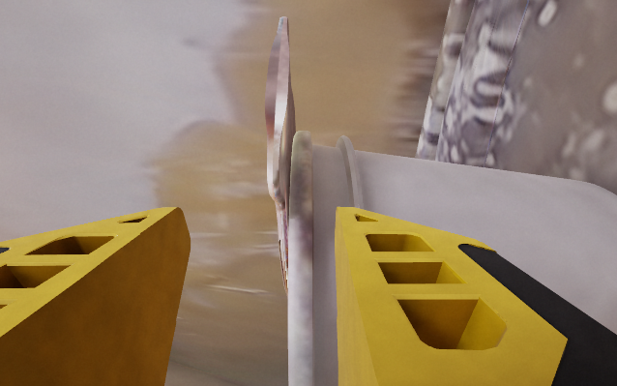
> Is point <455, 53> less than 20 cm out from the lens?
No
> Which is nearer in depth, point <334, 282> or point <439, 185>?
point <334, 282>
> Quick check: how far is point <306, 163> from point <298, 222>? Report lengths in centimetres.
3.2
> I want to know how far point <306, 163> is from the camera. Report lengths in centimetres.
15.2
